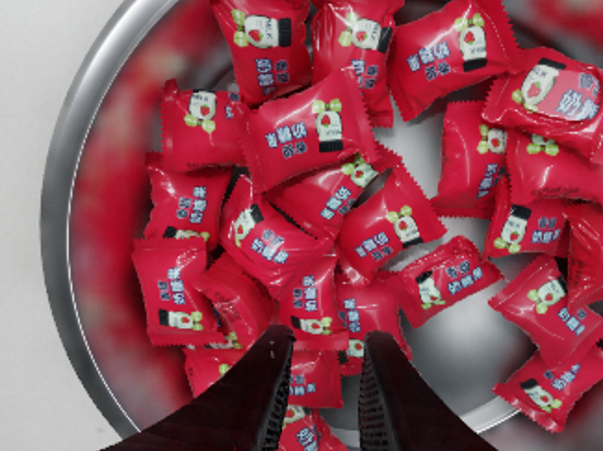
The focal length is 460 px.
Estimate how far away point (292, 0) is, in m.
0.129
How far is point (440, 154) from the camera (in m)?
0.164
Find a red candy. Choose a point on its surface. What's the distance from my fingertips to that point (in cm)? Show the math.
Where the fingertips would meet: at (328, 359), depth: about 12.3 cm
Red candy: at (182, 312), depth: about 16.9 cm
Ahead = object depth - fingertip depth = 16.9 - 12.3 = 4.6 cm
Right of the fingertips: about -5.2 cm
Down from the fingertips: about -0.8 cm
Straight-line distance = sqrt(ahead^2 + right^2 + down^2) = sqrt(4.6^2 + (-5.2)^2 + (-0.8)^2) = 7.0 cm
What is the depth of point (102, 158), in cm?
14.2
